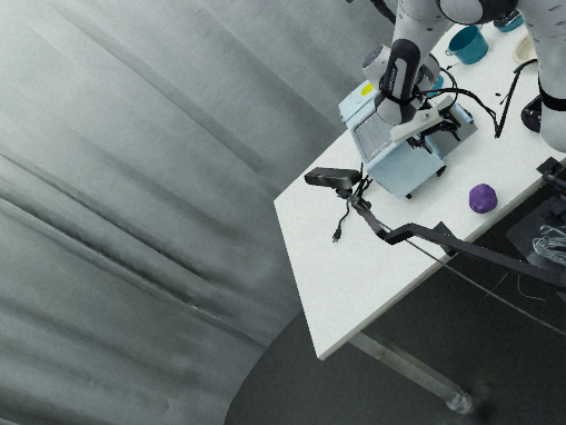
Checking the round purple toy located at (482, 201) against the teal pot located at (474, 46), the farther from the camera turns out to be the teal pot.
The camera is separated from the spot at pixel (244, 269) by 9.1 ft.
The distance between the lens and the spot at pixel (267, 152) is 8.0 ft.
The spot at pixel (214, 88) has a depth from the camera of 7.2 ft.
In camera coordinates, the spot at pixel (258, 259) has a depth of 9.1 ft.
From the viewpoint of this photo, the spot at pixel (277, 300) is 9.6 ft away.
